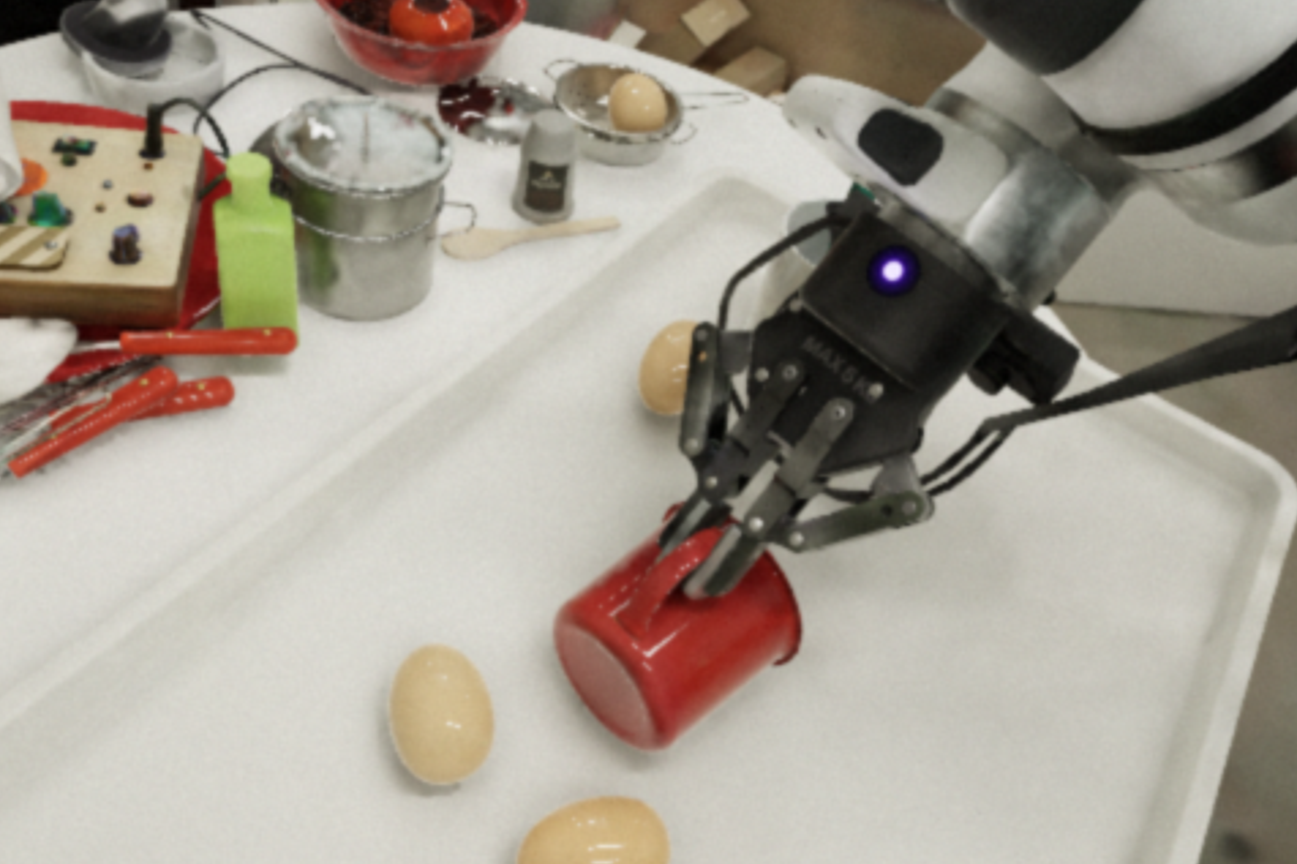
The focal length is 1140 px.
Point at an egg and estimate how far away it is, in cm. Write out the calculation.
Pixel: (459, 704)
Endpoints: (441, 643), (441, 784)
Size in pixels = 784 - 643 = 141 px
Physical size ≈ 5.9 cm
Depth = focal length × physical size / size in pixels = 1140 × 5.9 / 141 = 47.7 cm
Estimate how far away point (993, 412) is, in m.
0.743
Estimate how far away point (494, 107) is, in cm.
86.5
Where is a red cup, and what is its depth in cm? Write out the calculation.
Pixel: (655, 652)
Endpoints: (622, 556), (730, 698)
Size in pixels = √((730 - 622)² + (698 - 556)²) = 178 px
Physical size ≈ 7.9 cm
Depth = focal length × physical size / size in pixels = 1140 × 7.9 / 178 = 50.6 cm
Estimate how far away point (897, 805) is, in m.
0.536
